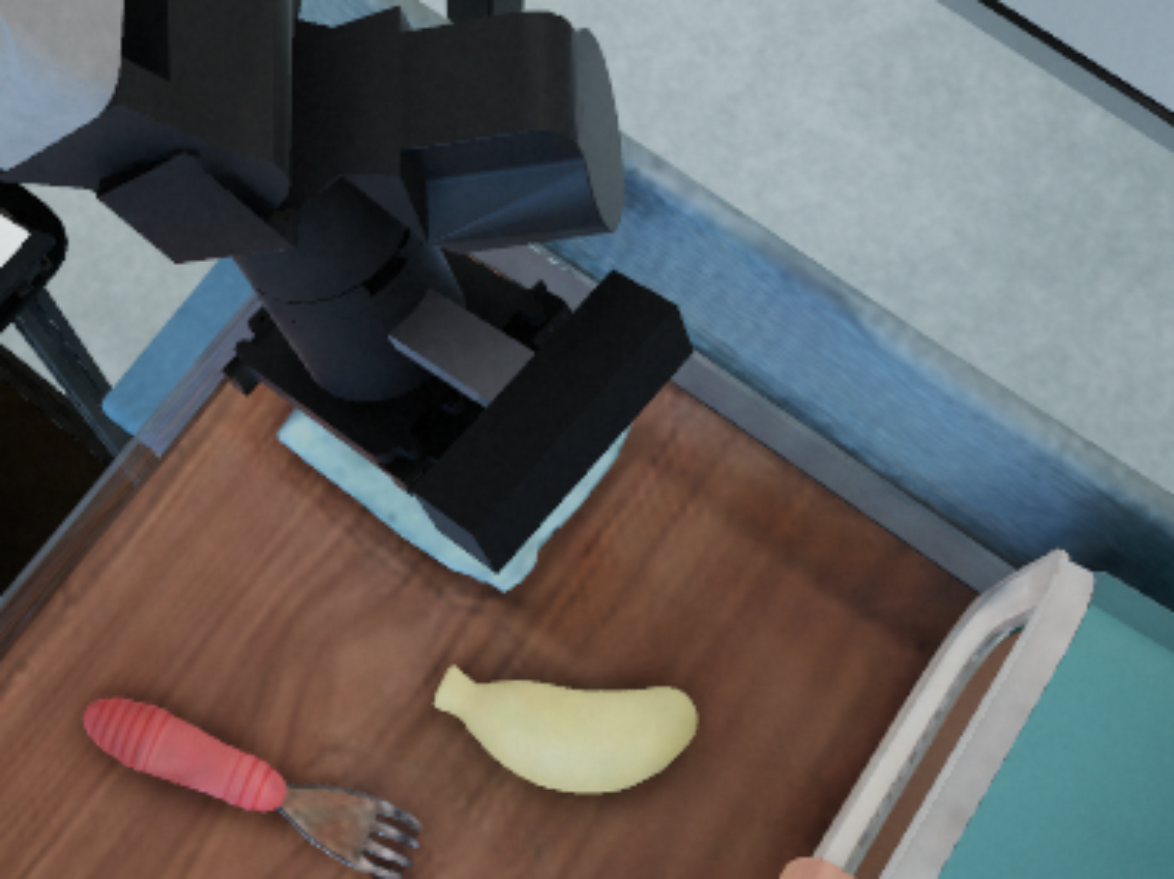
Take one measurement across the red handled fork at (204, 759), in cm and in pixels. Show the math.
Physical size ≈ 11.7 cm
Opposite edges: (87, 707), (372, 835)
Size in pixels = √((372 - 87)² + (835 - 707)²) = 312 px
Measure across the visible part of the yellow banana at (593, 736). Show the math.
Physical size ≈ 8.1 cm
Opposite edges: (463, 723), (686, 746)
Size in pixels = √((686 - 463)² + (746 - 723)²) = 224 px
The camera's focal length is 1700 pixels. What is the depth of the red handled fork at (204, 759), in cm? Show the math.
Depth = focal length × physical size / size in pixels = 1700 × 11.7 / 312 = 63.8 cm
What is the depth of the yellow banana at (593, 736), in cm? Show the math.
Depth = focal length × physical size / size in pixels = 1700 × 8.1 / 224 = 61.5 cm
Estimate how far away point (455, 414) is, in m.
0.539
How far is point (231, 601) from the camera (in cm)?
65.9
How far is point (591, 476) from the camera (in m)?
0.659
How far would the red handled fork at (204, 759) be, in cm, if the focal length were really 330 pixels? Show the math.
Depth = focal length × physical size / size in pixels = 330 × 11.7 / 312 = 12.4 cm
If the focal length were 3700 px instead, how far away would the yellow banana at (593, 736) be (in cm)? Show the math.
Depth = focal length × physical size / size in pixels = 3700 × 8.1 / 224 = 133.8 cm
